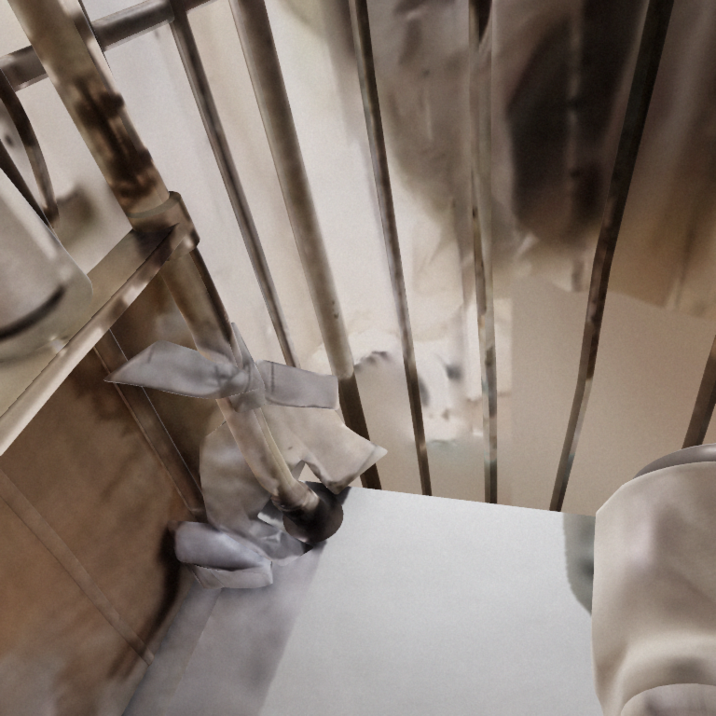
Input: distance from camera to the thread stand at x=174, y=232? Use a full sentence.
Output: In this image, the depth of the thread stand at x=174, y=232 is roughly 0.29 metres.
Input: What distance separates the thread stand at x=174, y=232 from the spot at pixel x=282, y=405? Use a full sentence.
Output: The Euclidean distance from the thread stand at x=174, y=232 to the spot at pixel x=282, y=405 measures 0.14 metres.
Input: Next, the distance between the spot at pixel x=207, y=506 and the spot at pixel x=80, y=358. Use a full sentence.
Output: The segment joining the spot at pixel x=207, y=506 and the spot at pixel x=80, y=358 has a length of 0.25 metres.
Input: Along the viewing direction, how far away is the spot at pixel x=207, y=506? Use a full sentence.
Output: The distance between the lens and the spot at pixel x=207, y=506 is 0.44 metres.
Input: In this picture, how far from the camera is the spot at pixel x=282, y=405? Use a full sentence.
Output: The distance from the camera to the spot at pixel x=282, y=405 comes out to 0.39 metres.
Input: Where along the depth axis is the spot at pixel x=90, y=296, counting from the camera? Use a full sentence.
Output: From where the picture was taken, the spot at pixel x=90, y=296 is about 0.23 metres away.
